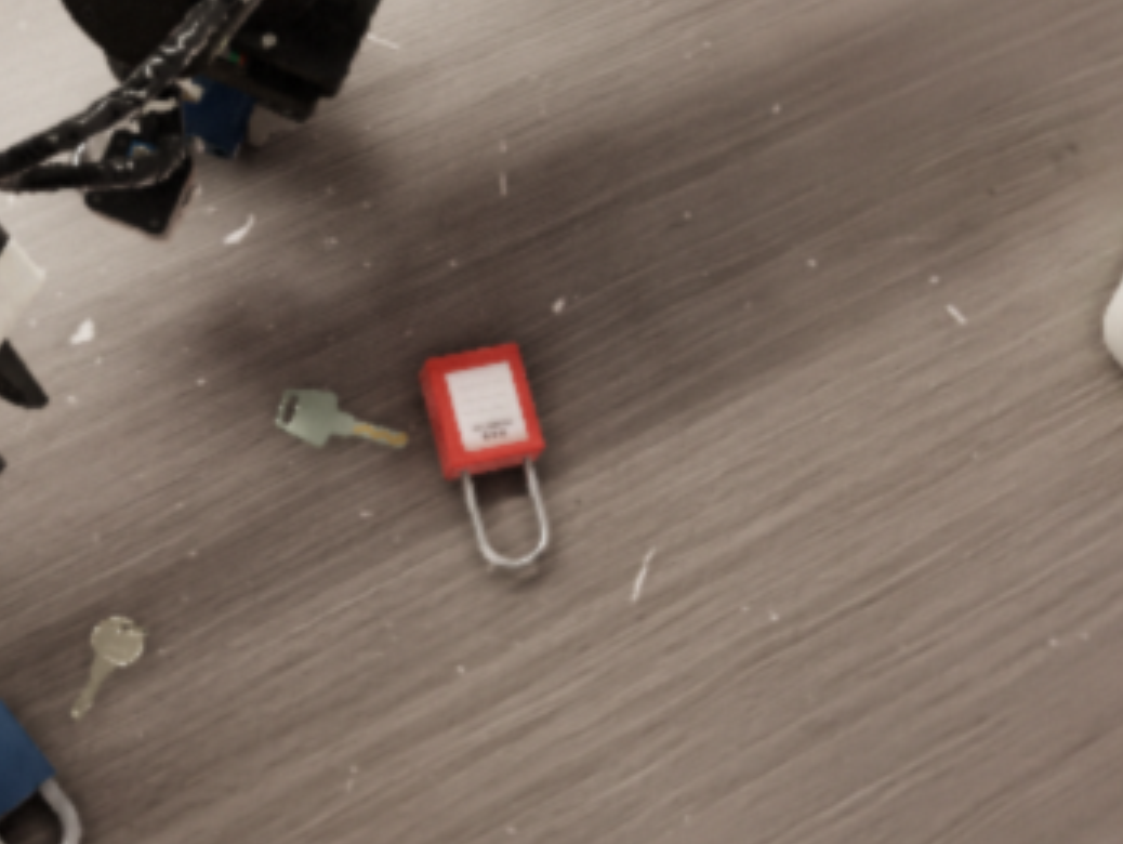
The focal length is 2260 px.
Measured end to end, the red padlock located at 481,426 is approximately 3.5 in.
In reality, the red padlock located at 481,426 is 1.6 in wide.
